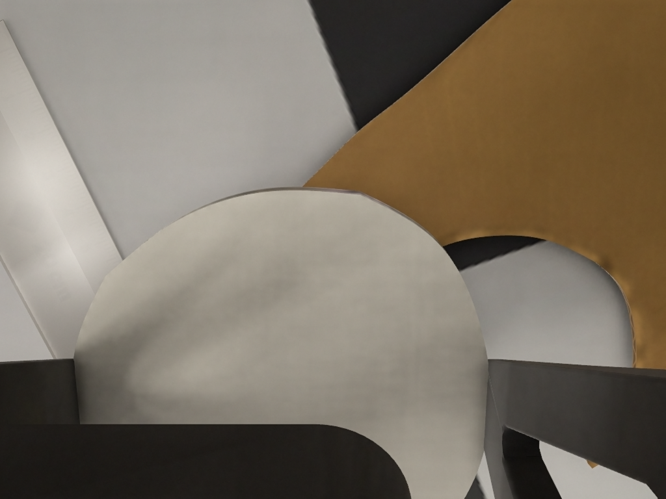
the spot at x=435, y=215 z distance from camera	16.9 cm.
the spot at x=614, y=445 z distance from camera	6.9 cm.
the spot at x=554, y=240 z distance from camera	17.0 cm.
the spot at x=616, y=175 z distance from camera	16.6 cm.
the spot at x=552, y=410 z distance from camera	8.6 cm.
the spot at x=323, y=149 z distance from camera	17.0 cm.
